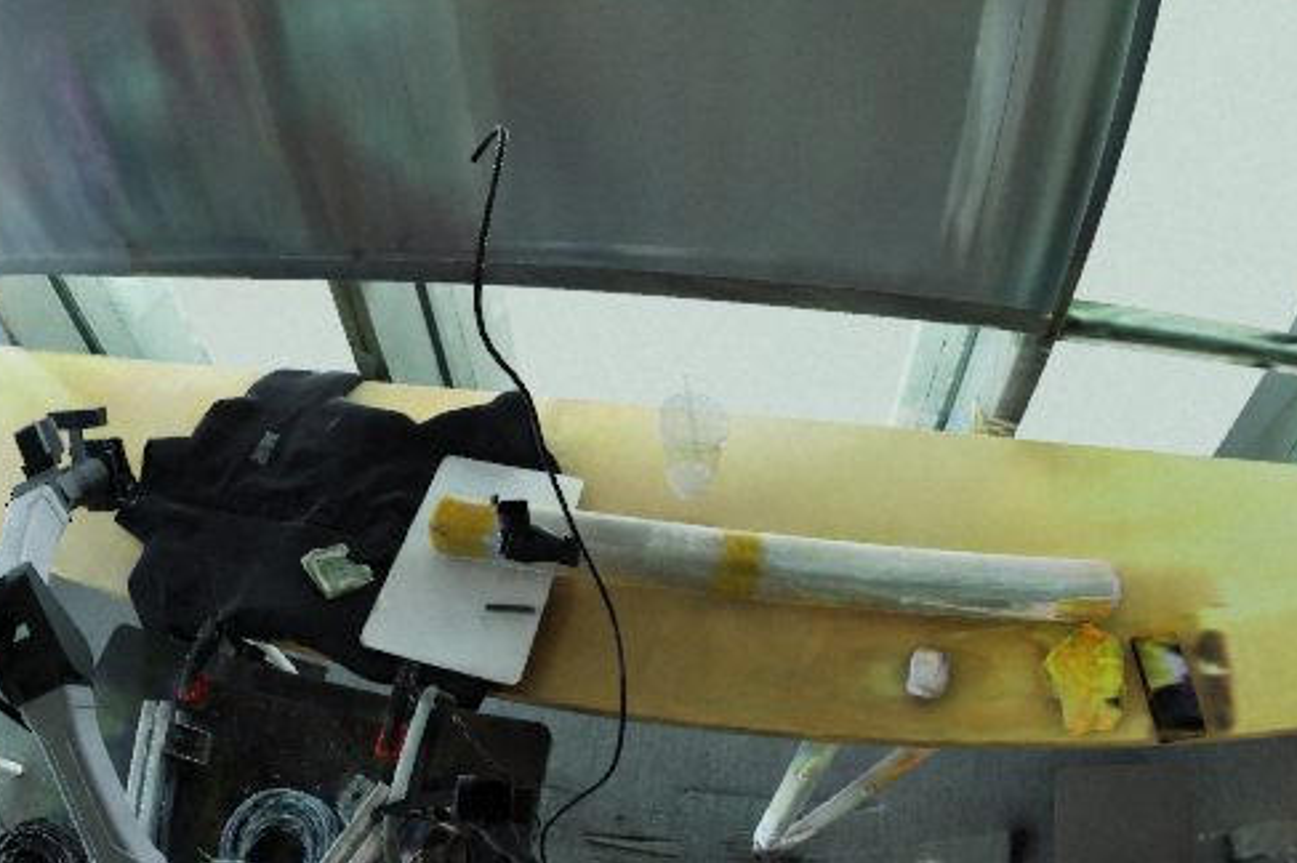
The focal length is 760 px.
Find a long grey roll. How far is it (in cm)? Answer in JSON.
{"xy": [968, 587], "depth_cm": 77.5}
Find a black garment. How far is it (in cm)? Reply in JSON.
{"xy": [238, 504], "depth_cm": 99.8}
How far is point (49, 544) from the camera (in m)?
0.660
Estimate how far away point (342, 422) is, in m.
1.050
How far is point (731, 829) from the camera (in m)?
1.268
